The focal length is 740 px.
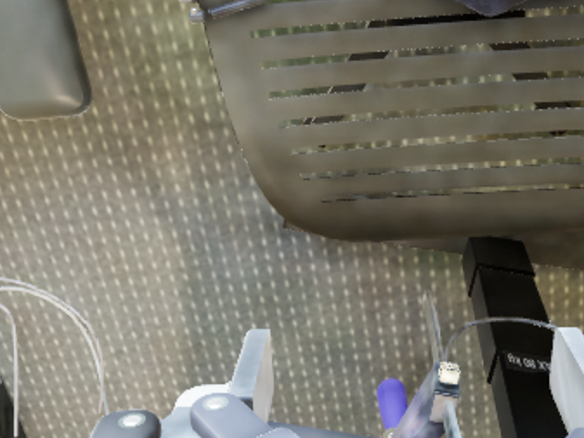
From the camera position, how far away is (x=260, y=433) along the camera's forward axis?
15.4 cm

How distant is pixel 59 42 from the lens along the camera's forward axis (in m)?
0.429

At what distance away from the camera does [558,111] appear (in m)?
0.646

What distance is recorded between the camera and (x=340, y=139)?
2.212 ft

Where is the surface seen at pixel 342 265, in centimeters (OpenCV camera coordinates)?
(8.2, 7.6, 118.5)

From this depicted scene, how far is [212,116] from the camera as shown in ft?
3.678

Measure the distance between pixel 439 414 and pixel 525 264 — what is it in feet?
1.645

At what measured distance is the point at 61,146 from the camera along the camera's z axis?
3.839 ft

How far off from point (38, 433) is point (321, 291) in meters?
0.622

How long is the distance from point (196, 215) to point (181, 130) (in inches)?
5.34

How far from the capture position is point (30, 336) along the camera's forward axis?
1313 mm

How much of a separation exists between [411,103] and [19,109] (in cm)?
34.3

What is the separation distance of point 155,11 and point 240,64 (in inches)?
18.68

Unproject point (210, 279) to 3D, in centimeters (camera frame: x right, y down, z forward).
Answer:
(-13.2, 10.1, 122.5)

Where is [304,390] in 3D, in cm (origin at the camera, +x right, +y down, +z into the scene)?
(2.2, 30.4, 128.6)

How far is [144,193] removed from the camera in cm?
118.1

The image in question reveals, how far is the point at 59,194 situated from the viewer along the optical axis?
120.1 cm

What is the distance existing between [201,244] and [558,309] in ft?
1.937
